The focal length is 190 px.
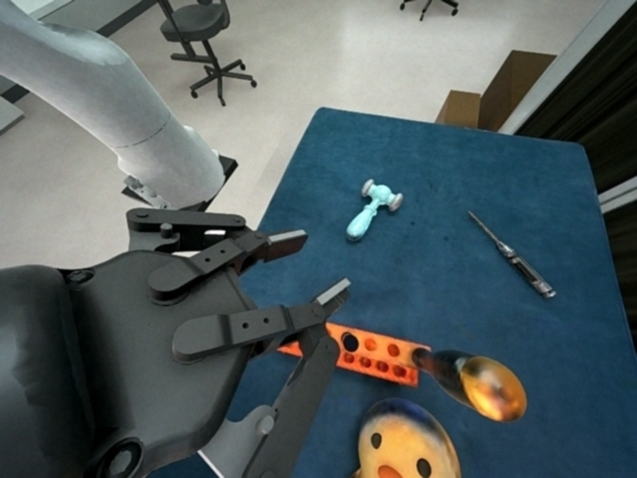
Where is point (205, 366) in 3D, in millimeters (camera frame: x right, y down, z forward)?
(-41, 46, 69)

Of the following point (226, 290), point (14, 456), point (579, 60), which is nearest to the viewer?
point (14, 456)

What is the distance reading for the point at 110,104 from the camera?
237mm

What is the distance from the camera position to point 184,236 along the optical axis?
0.114m

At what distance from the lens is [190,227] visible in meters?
0.111

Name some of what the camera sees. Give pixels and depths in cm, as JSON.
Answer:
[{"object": "small screwdriver", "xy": [531, 275], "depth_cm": 29.4}, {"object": "light blue toy hammer", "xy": [356, 231], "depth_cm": 33.0}, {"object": "black screwdriver", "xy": [483, 387], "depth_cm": 9.9}]

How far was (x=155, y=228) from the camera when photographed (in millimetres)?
102

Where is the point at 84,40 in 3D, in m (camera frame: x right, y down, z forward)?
(-0.260, -0.220, 0.210)

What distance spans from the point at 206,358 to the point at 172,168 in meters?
0.376

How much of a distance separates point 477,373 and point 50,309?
17.0cm

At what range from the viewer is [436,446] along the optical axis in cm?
18.4

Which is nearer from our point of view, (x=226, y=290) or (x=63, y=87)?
(x=226, y=290)

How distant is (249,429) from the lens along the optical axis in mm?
67

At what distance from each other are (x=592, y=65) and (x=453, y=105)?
0.633 m

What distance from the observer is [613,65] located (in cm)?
47.6

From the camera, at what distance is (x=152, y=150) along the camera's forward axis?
11.69 inches

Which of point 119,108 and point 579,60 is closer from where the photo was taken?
point 119,108

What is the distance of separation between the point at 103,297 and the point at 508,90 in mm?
1530
